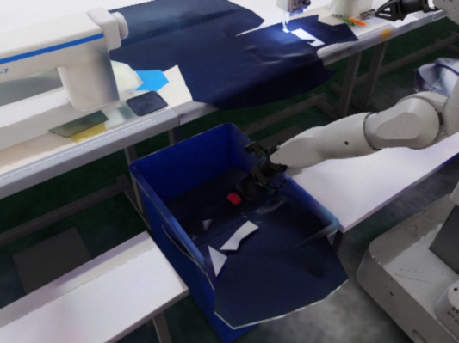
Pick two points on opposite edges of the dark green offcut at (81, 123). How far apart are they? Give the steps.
Physical size: about 14.1 cm
Edge pixels: (56, 134), (105, 115)
Size in the image = sqrt((105 - 56)^2 + (134 - 115)^2) = 53 px
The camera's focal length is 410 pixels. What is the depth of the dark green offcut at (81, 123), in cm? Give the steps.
Depth = focal length * physical size / size in the image = 410 * 14.1 / 53 = 109.1 cm
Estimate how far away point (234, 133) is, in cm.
156.2
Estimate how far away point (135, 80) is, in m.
1.312
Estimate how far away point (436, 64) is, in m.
1.808
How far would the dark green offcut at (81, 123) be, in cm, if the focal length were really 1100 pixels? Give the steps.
Depth = focal length * physical size / size in the image = 1100 * 14.1 / 53 = 292.6 cm
